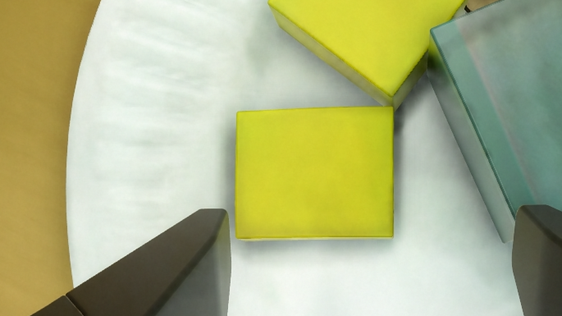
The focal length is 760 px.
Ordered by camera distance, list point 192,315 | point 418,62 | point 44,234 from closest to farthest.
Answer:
point 192,315 < point 418,62 < point 44,234

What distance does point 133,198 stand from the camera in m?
0.162

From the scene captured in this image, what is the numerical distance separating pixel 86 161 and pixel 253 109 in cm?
3.8

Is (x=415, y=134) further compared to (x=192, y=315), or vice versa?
(x=415, y=134)

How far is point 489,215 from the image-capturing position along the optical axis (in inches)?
6.27

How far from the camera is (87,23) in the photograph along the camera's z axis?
18.7 centimetres

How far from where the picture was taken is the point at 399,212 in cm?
16.3

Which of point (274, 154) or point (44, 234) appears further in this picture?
point (44, 234)

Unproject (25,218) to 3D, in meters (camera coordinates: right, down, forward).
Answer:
(-0.061, 0.014, 0.185)

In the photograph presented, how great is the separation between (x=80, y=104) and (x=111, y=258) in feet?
0.108

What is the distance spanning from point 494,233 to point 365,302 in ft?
0.102

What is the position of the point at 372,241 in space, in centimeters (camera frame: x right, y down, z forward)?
(2.0, 1.8, 16.4)

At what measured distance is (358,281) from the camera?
16.4 cm

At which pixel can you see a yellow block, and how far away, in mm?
(311, 161), 157 mm

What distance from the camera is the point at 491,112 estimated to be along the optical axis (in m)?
0.133

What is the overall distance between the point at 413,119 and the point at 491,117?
1.31 inches

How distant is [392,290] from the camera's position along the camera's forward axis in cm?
16.2

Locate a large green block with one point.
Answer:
(560, 61)

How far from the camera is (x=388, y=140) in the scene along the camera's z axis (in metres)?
0.155
